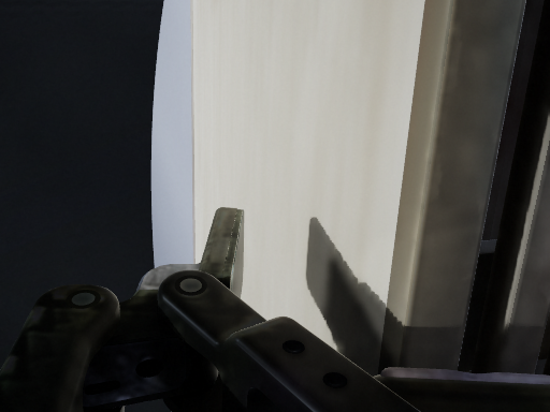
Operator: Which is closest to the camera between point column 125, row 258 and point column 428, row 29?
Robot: Point column 428, row 29.
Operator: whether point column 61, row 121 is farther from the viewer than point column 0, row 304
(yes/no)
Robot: Yes.
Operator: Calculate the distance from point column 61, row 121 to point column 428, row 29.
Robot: About 157.4 centimetres.
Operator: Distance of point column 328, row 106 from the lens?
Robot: About 14.8 centimetres.
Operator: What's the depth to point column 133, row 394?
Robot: About 11.2 centimetres.
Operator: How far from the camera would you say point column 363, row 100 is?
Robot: About 12.8 centimetres.
